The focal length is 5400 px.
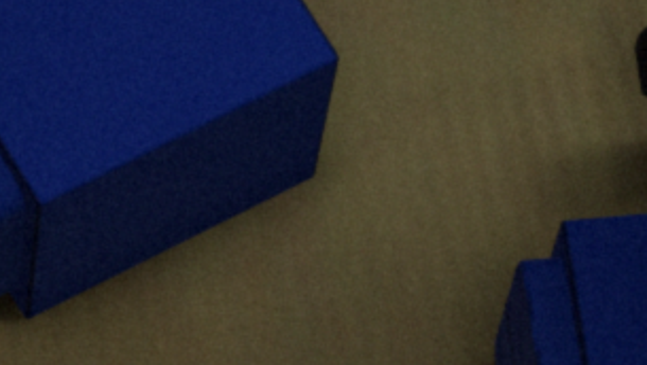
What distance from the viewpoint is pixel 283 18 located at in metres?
0.600

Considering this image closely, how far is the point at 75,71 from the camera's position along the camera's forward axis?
59.5 centimetres

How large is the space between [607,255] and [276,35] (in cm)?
4.4

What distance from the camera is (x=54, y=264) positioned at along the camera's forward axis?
605mm

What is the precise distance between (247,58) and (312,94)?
0.010 metres

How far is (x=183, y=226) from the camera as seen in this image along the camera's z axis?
0.617 meters

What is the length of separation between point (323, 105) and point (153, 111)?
2.4 centimetres

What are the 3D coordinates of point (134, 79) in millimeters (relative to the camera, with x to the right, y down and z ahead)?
(-21, -11, 595)

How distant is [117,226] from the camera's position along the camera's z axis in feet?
1.987

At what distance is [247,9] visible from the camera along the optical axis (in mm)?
600

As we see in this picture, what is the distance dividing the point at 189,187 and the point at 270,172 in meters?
0.013

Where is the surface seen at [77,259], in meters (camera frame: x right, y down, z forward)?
(-0.028, 0.009, 0.608)

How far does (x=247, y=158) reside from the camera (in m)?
0.610

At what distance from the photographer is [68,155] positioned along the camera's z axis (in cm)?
59.0

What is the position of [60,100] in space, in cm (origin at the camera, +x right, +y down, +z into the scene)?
(-2.9, -0.9, 59.3)

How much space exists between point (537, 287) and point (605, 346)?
0.035 feet

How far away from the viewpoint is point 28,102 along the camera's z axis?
0.593 m
